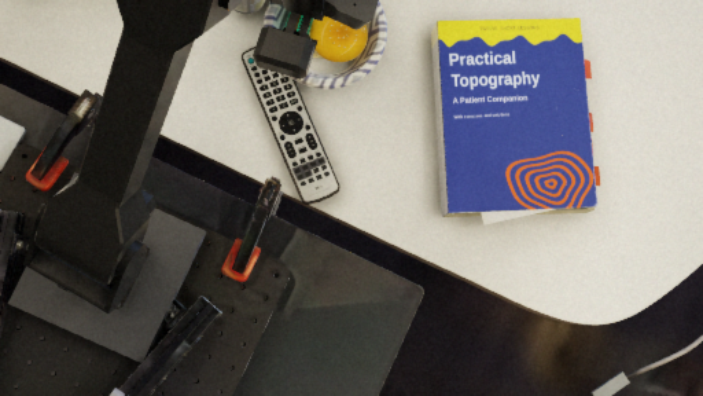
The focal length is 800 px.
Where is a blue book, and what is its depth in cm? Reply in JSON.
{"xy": [497, 105], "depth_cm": 97.6}
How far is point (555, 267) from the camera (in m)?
0.997
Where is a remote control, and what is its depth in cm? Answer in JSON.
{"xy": [297, 134], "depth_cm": 97.1}
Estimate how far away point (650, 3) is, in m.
1.059
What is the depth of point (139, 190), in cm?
63.9
